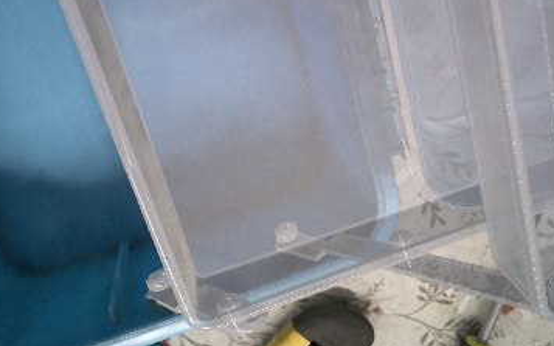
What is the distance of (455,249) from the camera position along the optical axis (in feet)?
0.938

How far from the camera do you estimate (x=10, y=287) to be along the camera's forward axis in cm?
23.5

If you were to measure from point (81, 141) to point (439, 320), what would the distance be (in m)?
0.192

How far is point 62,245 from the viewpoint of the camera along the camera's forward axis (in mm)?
249

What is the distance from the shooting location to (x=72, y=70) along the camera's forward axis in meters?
0.229

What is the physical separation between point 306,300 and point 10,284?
0.421ft

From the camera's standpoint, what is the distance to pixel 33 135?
0.770ft

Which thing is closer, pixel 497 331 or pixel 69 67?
pixel 69 67

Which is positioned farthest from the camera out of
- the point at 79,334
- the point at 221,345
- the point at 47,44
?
the point at 221,345

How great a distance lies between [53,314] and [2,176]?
60mm

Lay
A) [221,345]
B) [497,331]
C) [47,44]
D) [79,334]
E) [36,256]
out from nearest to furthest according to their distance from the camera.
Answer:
[79,334], [47,44], [36,256], [221,345], [497,331]

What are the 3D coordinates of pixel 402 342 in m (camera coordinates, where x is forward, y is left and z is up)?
(0.296, -0.064, -0.086)

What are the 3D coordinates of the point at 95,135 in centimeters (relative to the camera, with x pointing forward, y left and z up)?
(23.9, 7.3, 1.5)

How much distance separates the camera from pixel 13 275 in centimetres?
24.2

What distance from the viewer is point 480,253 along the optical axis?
0.949ft

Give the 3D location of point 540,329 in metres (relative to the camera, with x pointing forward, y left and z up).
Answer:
(0.309, -0.141, -0.084)

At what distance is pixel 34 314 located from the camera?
8.74 inches

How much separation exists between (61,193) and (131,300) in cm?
6.0

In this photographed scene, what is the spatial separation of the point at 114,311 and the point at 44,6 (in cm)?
11.5

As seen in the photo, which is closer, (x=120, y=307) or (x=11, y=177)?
(x=120, y=307)

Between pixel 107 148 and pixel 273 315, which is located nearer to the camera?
pixel 107 148

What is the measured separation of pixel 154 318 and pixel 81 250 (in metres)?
0.070

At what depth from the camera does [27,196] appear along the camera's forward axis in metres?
0.241
